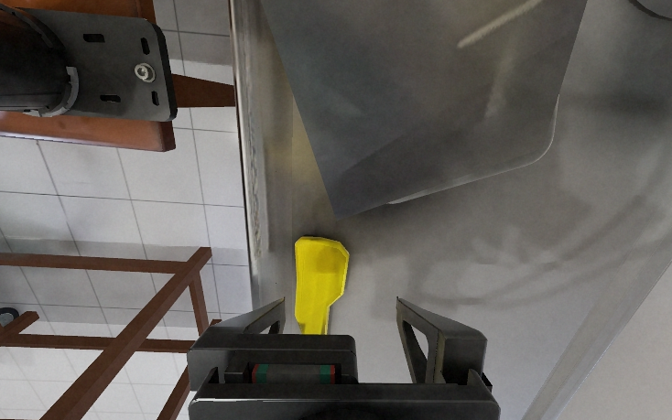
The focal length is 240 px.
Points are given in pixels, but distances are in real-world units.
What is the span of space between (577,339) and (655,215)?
0.504 ft

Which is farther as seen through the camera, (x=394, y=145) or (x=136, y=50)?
(x=136, y=50)

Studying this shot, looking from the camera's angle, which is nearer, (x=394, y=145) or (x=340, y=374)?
(x=340, y=374)

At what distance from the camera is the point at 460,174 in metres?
0.135

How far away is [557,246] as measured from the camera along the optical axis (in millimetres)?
225

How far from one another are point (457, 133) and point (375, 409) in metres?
0.125

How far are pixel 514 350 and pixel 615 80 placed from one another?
27.6 cm

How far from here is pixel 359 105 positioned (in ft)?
0.395

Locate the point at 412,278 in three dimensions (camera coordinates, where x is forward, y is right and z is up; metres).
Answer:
(0.238, 0.075, -0.067)

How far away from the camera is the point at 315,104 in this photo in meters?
0.120

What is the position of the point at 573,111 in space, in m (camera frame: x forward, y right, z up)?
(0.178, 0.175, 0.073)

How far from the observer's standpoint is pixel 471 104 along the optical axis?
12.1cm

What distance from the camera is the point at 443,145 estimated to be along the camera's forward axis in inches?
5.06

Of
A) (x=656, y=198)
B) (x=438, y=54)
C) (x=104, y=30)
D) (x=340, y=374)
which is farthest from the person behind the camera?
(x=656, y=198)

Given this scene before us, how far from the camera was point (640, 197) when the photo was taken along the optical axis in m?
0.206

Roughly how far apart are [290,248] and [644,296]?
1.129 feet

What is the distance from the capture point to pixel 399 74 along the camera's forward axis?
0.115m
